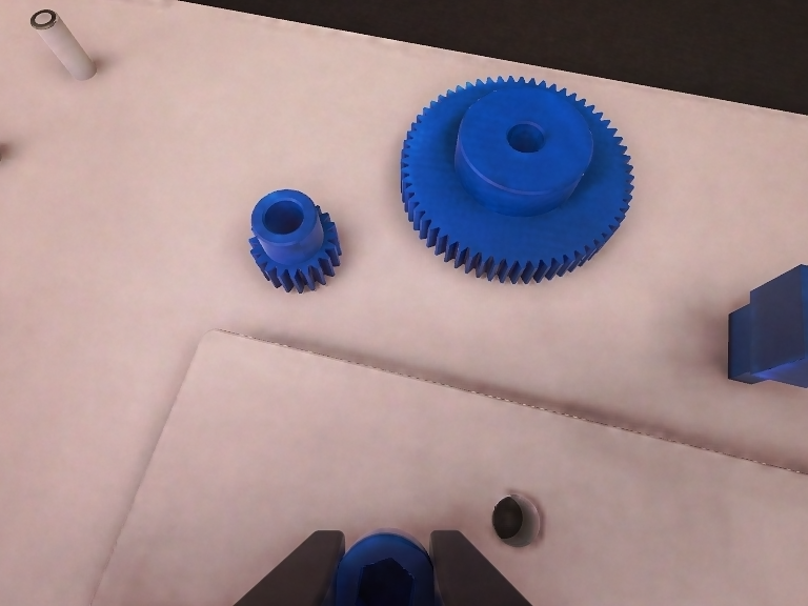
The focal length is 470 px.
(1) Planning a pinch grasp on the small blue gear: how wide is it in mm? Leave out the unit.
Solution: 22
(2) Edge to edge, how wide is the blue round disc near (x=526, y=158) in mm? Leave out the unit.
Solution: 62
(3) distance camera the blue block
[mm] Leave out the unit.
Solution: 94
